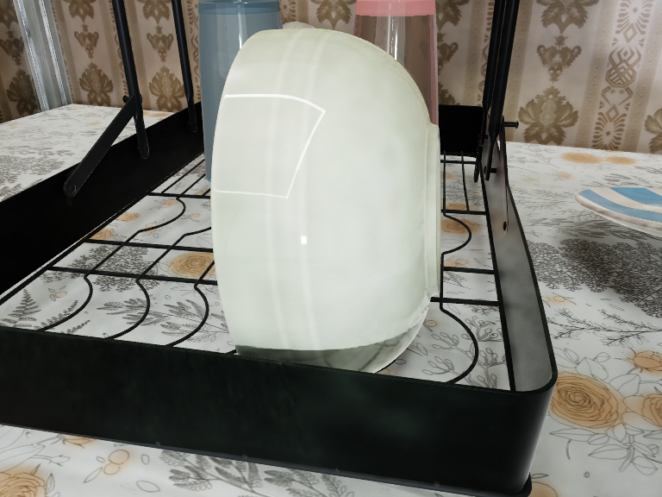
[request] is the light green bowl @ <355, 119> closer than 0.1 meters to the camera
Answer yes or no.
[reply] no
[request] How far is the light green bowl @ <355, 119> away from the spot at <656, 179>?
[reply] about 0.480 meters
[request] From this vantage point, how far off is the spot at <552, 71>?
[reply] about 0.651 meters
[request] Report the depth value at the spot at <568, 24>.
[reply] about 0.626 meters
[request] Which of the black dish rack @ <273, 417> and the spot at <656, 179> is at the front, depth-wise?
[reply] the black dish rack @ <273, 417>
